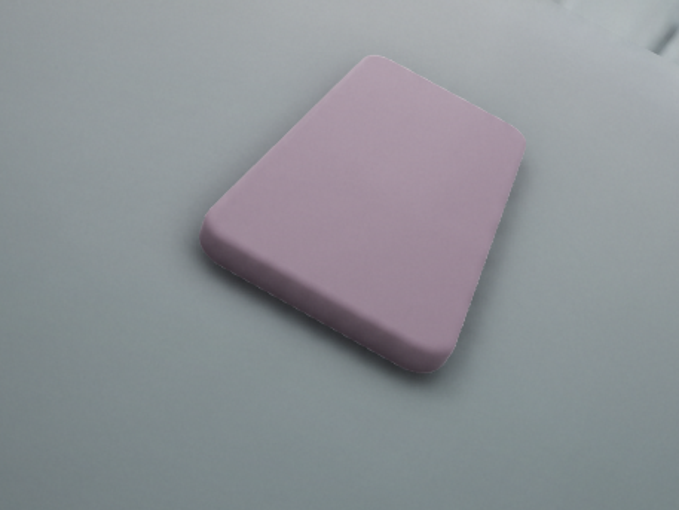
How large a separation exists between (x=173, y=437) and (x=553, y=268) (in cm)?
13.4

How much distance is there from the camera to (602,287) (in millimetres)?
241

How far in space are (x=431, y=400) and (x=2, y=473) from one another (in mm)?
88

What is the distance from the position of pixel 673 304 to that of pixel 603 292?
2.7 centimetres

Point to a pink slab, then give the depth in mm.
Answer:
(395, 179), 226 mm

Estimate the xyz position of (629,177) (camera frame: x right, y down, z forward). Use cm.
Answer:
(11.0, -2.9, 30.9)

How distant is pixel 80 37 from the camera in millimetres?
235

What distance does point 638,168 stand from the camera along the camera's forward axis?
1.047 feet

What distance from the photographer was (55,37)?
22.9 centimetres

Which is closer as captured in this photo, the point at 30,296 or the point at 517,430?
the point at 30,296

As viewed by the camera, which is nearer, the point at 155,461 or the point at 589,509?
the point at 155,461

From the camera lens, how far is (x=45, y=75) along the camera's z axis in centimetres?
21.4

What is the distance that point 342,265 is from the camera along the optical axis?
187 millimetres

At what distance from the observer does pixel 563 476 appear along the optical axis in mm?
175

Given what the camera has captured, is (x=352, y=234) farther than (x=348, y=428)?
Yes

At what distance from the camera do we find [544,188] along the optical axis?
275 millimetres

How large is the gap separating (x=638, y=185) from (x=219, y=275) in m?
0.19

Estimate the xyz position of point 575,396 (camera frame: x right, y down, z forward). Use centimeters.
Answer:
(5.7, 3.4, 19.7)
